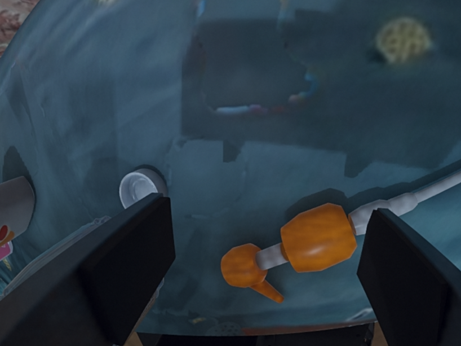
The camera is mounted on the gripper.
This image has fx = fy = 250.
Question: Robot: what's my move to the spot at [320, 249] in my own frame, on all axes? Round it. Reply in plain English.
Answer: 3cm to the right, 3cm down and 4cm forward in the hand's frame.

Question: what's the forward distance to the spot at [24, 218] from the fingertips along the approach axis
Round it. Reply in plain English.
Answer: About 9cm.

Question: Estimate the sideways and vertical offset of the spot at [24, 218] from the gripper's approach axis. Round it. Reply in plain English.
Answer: The in-plane displacement from the gripper axis to the spot at [24, 218] amounts to 27cm to the left and 4cm down.

